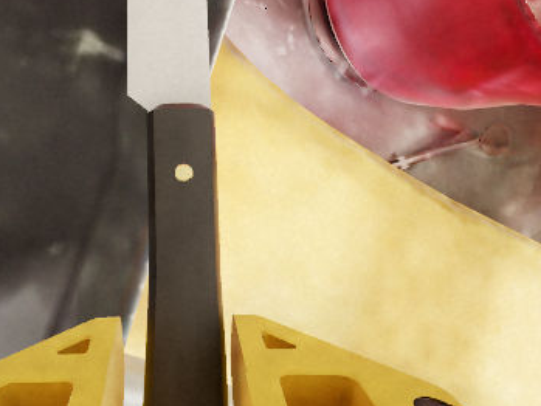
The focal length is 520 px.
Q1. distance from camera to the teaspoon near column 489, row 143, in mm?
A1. 450

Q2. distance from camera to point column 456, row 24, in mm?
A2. 270

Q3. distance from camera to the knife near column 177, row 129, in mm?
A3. 92

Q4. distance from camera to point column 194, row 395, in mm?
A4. 87

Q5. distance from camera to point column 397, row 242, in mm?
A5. 210

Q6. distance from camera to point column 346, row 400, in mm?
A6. 77

